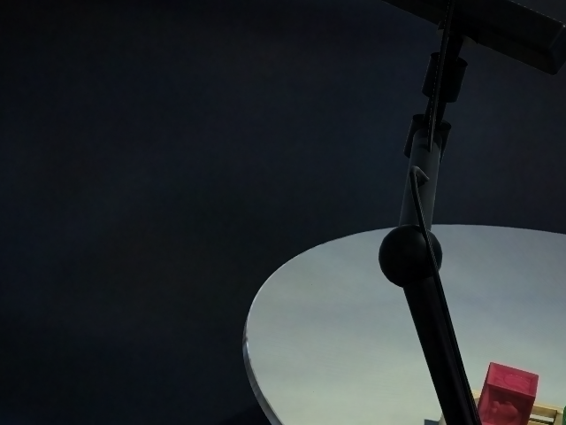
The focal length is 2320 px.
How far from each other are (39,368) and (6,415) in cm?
9.2

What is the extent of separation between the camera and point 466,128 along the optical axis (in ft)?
10.649

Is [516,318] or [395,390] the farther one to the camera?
[516,318]

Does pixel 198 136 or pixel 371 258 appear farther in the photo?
pixel 198 136

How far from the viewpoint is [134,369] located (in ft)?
11.107

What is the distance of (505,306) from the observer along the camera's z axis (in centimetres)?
287.8

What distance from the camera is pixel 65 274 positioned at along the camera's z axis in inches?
130.76

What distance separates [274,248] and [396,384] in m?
0.726

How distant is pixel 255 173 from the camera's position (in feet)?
10.712

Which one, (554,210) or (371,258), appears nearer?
(371,258)

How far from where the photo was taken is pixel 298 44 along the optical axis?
319.0 cm

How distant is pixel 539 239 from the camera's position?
3103 millimetres

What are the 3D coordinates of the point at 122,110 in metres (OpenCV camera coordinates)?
(-0.222, -0.142, 3.222)

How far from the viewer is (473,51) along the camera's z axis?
3.200 meters

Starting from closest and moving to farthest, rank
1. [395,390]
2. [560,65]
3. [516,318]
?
[560,65] < [395,390] < [516,318]

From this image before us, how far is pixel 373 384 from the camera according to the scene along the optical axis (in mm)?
2601

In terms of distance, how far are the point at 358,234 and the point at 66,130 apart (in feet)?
1.615

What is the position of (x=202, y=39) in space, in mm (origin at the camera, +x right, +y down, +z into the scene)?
(-111, -237, 3183)

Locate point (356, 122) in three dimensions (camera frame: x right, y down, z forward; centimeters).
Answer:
(10.3, -12.5, 323.8)

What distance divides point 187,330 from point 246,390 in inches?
5.15

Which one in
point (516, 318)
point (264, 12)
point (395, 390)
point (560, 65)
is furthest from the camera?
point (264, 12)

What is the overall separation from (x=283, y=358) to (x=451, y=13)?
34.38 inches

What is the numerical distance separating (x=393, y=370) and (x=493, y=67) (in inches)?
27.59
